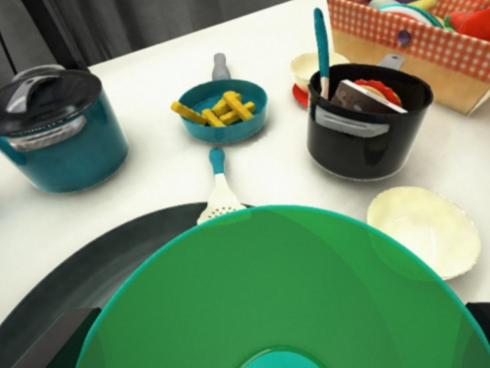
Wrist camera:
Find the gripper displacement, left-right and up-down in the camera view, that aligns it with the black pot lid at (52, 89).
21.4 centimeters to the left / 5.2 centimeters up.

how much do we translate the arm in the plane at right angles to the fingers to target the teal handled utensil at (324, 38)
4.9 centimeters to the right / 10.1 centimeters up.

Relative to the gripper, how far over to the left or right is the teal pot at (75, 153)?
19.2 centimeters to the left.

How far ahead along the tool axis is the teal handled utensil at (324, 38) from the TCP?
Approximately 26.9 centimeters.

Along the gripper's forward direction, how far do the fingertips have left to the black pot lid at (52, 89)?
Approximately 23.4 centimeters.

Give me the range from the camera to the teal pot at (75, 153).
Approximately 28.3 centimeters.

